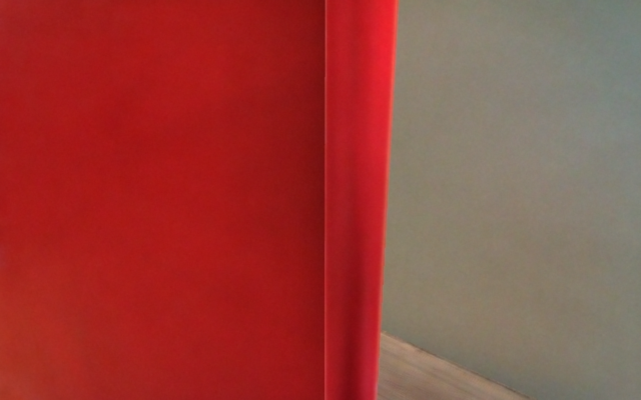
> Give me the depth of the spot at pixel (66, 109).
13.1 centimeters
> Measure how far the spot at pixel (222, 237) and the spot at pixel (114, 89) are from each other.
3.9 centimeters
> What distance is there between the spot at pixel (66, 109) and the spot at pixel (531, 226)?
44.0 centimeters
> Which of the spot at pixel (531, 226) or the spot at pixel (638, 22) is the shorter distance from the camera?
The spot at pixel (638, 22)
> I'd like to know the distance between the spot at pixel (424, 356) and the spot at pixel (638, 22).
35.0 centimeters
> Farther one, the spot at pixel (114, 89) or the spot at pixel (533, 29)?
The spot at pixel (533, 29)
